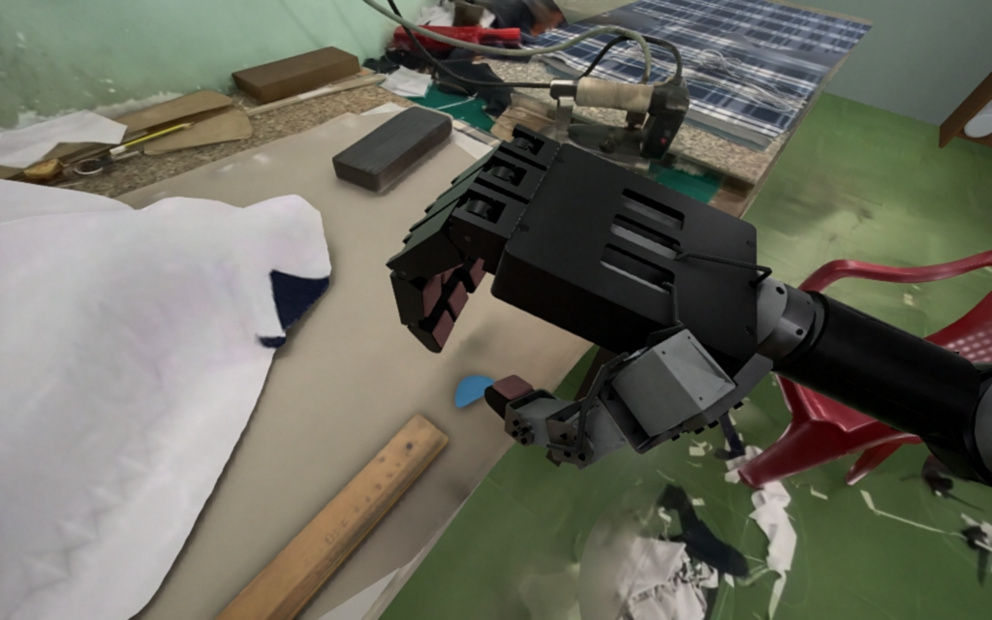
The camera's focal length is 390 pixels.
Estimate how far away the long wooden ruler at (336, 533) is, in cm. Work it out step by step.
Real span ≈ 3.6 cm
Opposite edges: (317, 514), (353, 550)
Span in pixels = √((353 − 317)² + (550 − 514)²) = 51 px
Depth = focal length × real span ÷ span in pixels = 390 × 3.6 ÷ 51 = 27.5 cm
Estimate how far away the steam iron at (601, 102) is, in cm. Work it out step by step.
Real span ≈ 19.1 cm
Opposite edges: (551, 84), (677, 131)
Span in pixels = √((677 − 551)² + (131 − 84)²) = 134 px
Depth = focal length × real span ÷ span in pixels = 390 × 19.1 ÷ 134 = 55.6 cm
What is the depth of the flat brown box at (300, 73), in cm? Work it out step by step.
Real span ≈ 21.5 cm
Opposite edges: (240, 90), (358, 58)
Span in pixels = √((358 − 240)² + (90 − 58)²) = 122 px
Depth = focal length × real span ÷ span in pixels = 390 × 21.5 ÷ 122 = 68.7 cm
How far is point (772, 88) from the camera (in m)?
0.837
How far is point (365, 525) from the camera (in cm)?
27.1
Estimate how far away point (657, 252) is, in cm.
21.8
